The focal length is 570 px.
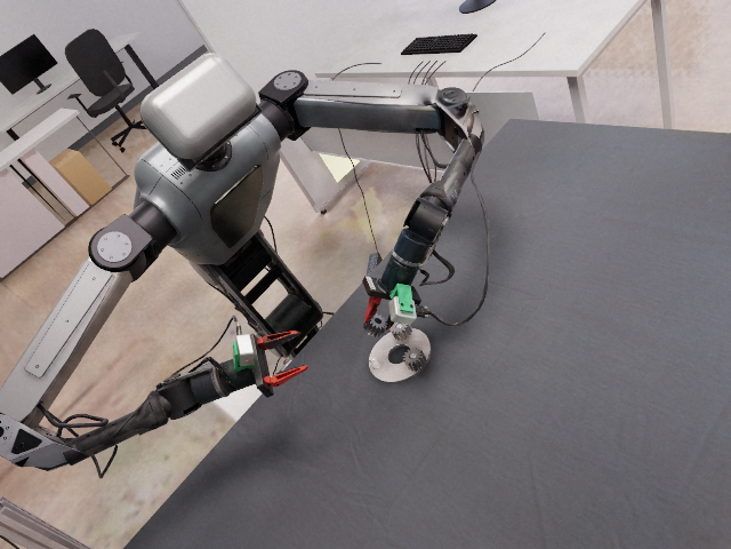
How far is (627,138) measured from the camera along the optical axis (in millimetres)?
1362

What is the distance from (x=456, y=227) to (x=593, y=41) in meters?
1.109

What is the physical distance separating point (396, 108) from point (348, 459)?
0.691 meters

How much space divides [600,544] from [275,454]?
0.618 metres

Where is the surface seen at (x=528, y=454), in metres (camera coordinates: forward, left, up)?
(0.922, -0.265, -0.293)

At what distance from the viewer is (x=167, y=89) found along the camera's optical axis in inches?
35.84

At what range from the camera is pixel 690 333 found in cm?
95.0

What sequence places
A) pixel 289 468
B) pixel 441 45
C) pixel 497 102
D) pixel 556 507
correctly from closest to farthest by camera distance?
pixel 556 507 < pixel 289 468 < pixel 497 102 < pixel 441 45

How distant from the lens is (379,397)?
1.132 meters

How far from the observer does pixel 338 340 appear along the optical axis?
51.05 inches

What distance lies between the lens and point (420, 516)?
926 mm

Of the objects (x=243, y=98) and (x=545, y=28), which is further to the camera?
(x=545, y=28)

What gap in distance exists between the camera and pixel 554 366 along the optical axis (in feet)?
3.330

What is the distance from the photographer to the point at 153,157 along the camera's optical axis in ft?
3.509

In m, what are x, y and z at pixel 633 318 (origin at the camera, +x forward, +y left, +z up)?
(1.016, -0.480, -0.079)

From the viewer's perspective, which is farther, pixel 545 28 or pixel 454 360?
pixel 545 28

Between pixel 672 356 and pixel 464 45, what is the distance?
1863 mm

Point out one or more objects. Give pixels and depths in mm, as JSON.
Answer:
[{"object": "keyboard", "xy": [463, 42], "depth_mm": 2432}, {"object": "silver carrier plate", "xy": [377, 359], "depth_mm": 1194}]
